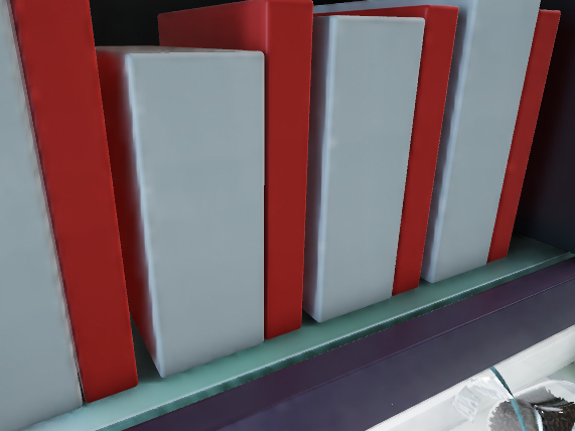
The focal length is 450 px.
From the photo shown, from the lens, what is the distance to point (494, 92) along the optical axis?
267mm

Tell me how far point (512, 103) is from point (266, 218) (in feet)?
0.57

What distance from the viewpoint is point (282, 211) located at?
214 mm

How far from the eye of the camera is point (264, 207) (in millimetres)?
210

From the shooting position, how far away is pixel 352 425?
0.764ft

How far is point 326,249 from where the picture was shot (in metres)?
0.24

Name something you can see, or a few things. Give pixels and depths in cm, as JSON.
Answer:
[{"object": "red box", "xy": [216, 29], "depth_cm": 22.0}]

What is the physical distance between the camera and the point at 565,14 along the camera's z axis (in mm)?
322

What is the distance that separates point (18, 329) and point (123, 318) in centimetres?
3.9

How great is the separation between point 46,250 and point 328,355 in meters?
0.14

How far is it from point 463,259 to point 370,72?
155 millimetres

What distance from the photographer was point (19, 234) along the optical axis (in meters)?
0.15

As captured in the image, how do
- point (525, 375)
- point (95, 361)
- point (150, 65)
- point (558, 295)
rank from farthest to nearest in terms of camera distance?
point (525, 375) → point (558, 295) → point (95, 361) → point (150, 65)

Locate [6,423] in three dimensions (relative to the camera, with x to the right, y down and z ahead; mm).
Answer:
(-112, 83, 172)

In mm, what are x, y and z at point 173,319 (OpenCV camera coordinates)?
(-51, 47, 199)

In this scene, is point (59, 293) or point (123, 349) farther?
point (123, 349)

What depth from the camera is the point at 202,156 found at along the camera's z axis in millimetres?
182

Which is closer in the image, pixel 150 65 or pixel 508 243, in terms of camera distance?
pixel 150 65
